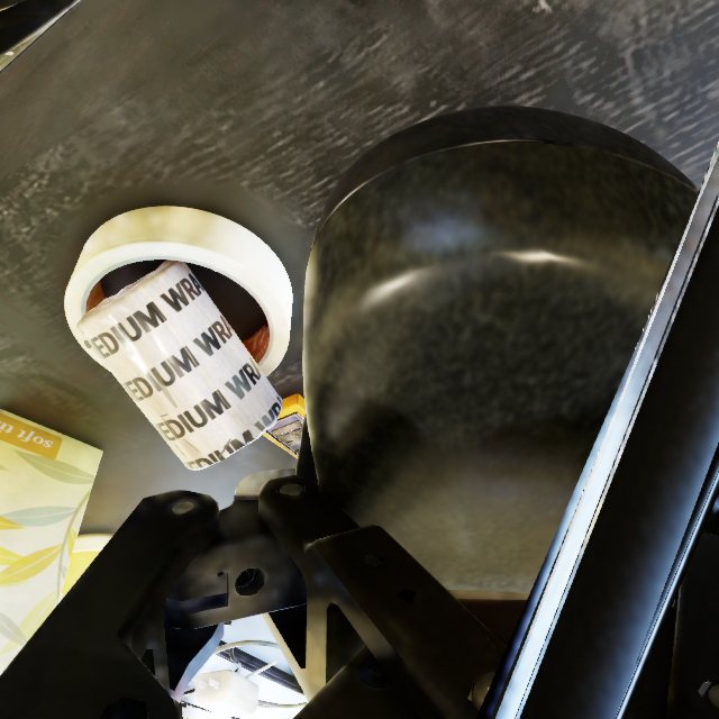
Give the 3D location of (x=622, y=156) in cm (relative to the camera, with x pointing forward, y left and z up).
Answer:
(8.4, -3.3, 2.6)

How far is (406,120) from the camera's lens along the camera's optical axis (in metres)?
0.239

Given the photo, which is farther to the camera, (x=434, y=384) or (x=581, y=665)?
(x=434, y=384)

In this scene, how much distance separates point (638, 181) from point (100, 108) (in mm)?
211

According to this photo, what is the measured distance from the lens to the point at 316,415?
0.099 metres

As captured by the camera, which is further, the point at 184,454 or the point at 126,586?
the point at 184,454

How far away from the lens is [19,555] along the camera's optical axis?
13.12 inches

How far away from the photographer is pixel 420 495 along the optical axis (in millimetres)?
105

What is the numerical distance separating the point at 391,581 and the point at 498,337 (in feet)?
0.115

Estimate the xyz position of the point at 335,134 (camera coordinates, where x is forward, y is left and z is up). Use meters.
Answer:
(0.243, 0.009, 0.083)

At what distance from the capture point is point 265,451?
0.397 meters

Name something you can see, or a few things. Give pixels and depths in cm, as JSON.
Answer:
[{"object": "bandage roll", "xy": [146, 345], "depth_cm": 25.3}, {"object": "tape roll", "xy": [180, 230], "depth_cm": 25.6}, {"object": "white power adapter", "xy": [215, 686], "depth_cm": 63.5}]

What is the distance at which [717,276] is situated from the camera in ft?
0.076

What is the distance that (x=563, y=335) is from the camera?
0.263ft

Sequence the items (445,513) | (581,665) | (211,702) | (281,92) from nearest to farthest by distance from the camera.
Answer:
(581,665) → (445,513) → (281,92) → (211,702)

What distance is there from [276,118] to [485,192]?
0.589ft

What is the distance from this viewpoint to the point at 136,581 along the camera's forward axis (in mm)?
93
